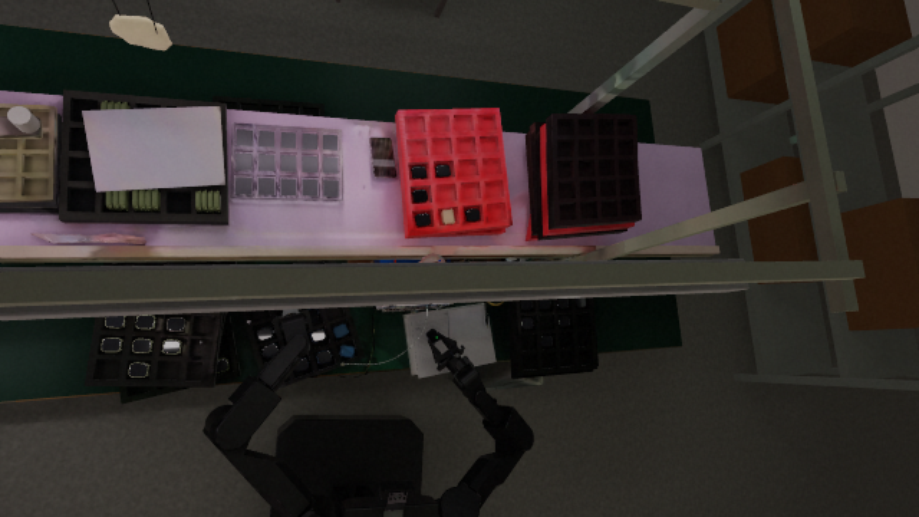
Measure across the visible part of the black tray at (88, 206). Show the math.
Actual size ≈ 34.5 cm
Edges: (143, 223), (144, 96)
Apparent size = √((144 − 143)² + (223 − 96)²) = 127 px
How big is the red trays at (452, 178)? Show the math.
Actual size ≈ 39.1 cm
Edges: (445, 109), (459, 232)
Apparent size = √((459 − 445)² + (232 − 109)²) = 124 px
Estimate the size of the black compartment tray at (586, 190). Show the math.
Actual size ≈ 34.8 cm
Edges: (589, 113), (595, 225)
Apparent size = √((595 − 589)² + (225 − 113)²) = 112 px
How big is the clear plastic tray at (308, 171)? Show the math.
Actual size ≈ 30.5 cm
Edges: (231, 160), (342, 162)
Apparent size = √((342 − 231)² + (162 − 160)²) = 111 px
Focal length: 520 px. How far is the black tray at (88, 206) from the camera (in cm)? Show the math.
Depth = focal length × actual size / apparent size = 520 × 34.5 / 127 = 141.3 cm
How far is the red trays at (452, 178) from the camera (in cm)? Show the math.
Depth = focal length × actual size / apparent size = 520 × 39.1 / 124 = 164.0 cm
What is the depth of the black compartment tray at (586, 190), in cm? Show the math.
Depth = focal length × actual size / apparent size = 520 × 34.8 / 112 = 161.6 cm
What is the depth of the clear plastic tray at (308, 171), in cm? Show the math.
Depth = focal length × actual size / apparent size = 520 × 30.5 / 111 = 142.9 cm
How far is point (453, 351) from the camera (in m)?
1.583
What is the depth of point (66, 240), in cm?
127.2
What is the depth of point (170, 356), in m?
1.426
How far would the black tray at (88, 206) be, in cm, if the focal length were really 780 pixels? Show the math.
Depth = focal length × actual size / apparent size = 780 × 34.5 / 127 = 211.9 cm
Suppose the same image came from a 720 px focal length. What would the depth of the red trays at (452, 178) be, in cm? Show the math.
Depth = focal length × actual size / apparent size = 720 × 39.1 / 124 = 227.0 cm
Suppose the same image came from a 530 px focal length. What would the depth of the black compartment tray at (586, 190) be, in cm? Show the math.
Depth = focal length × actual size / apparent size = 530 × 34.8 / 112 = 164.7 cm
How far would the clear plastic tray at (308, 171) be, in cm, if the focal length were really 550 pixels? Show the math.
Depth = focal length × actual size / apparent size = 550 × 30.5 / 111 = 151.1 cm
